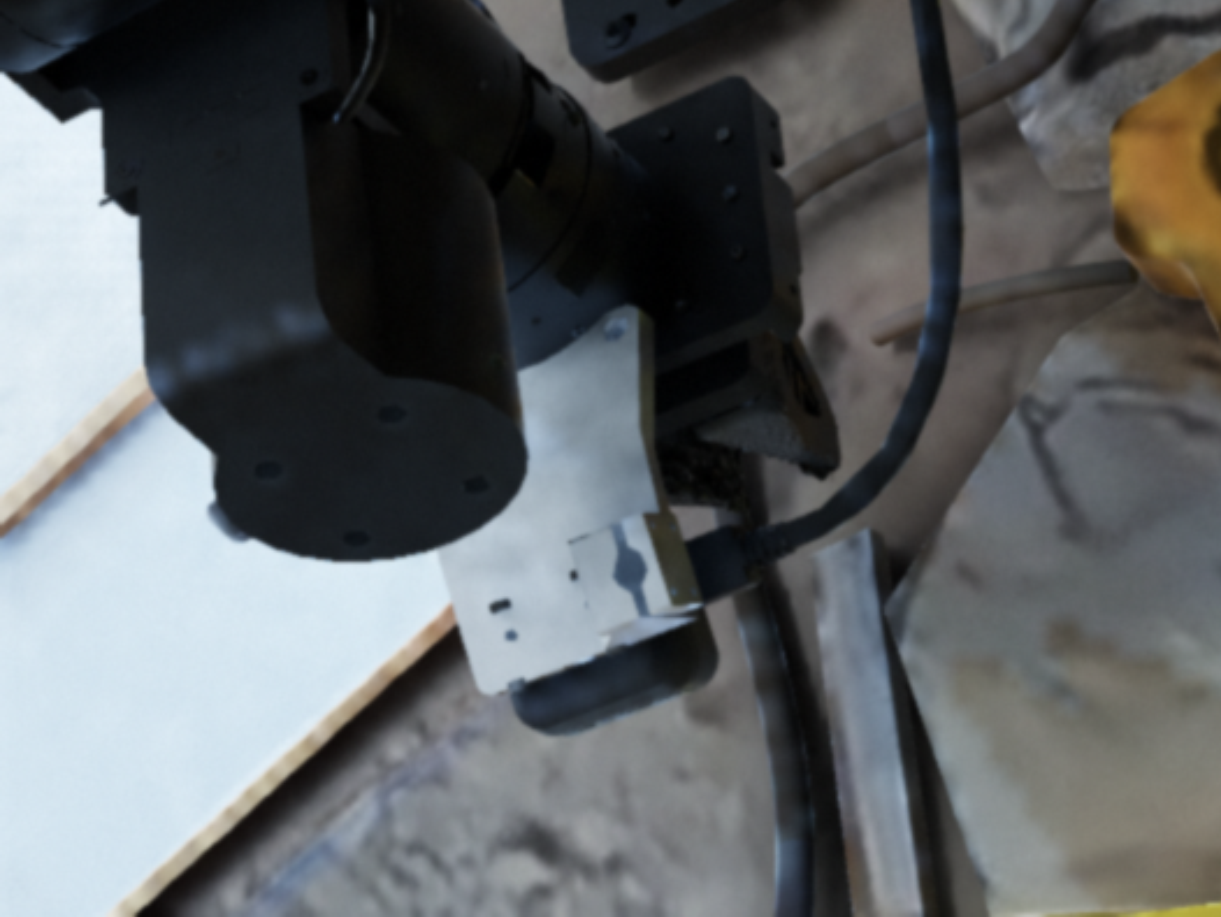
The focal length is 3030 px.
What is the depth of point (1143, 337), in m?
0.750
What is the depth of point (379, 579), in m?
0.821
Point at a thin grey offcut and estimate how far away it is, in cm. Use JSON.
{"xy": [890, 813], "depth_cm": 72.3}
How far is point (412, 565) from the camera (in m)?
0.818
